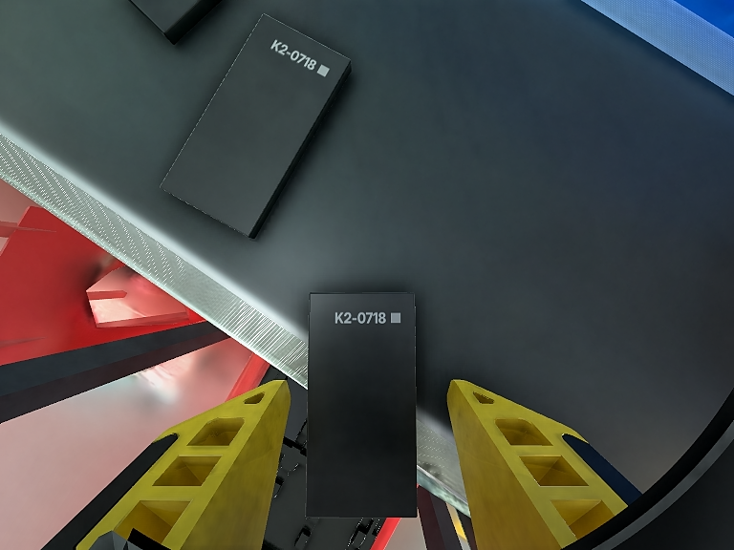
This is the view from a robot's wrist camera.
Hey, which is nearer the camera, the spot at x=381, y=520 or the spot at x=13, y=309?
A: the spot at x=381, y=520
B: the spot at x=13, y=309
-> A
Find the distance between the spot at x=124, y=354 and the camera.
A: 39 cm
B: 14 cm
C: 23 cm
-> A
Tell me the distance from the viewpoint to the spot at x=553, y=423.
A: 4 cm
B: 2 cm
C: 8 cm
D: 1 cm
-> C
I need to know which is nearer the camera, the spot at x=345, y=549 or the spot at x=374, y=504.
A: the spot at x=374, y=504
B: the spot at x=345, y=549
-> A
